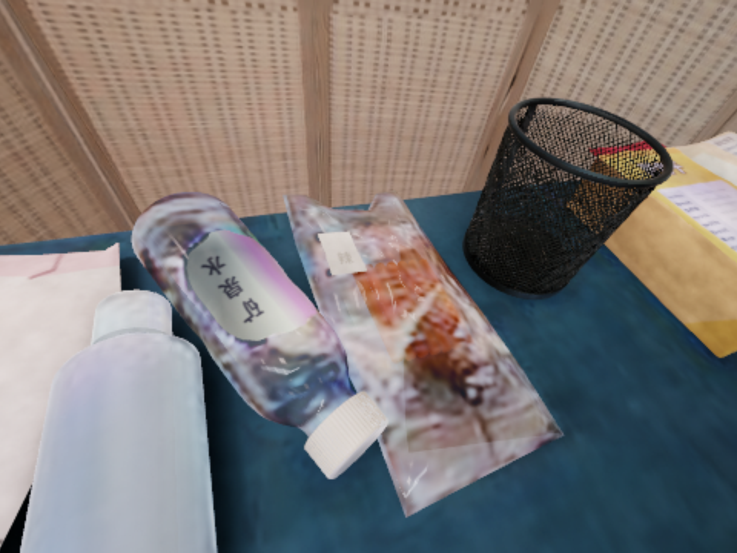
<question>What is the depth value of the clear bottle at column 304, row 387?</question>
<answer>Roughly 5.3 inches</answer>
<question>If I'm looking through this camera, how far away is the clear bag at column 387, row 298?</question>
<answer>Roughly 7.4 inches</answer>
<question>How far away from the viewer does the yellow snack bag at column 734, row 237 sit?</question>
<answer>Roughly 7.9 inches</answer>
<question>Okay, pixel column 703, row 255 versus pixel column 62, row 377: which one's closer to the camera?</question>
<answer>Pixel column 62, row 377</answer>
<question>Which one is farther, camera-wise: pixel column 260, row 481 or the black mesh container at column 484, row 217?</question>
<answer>The black mesh container at column 484, row 217</answer>
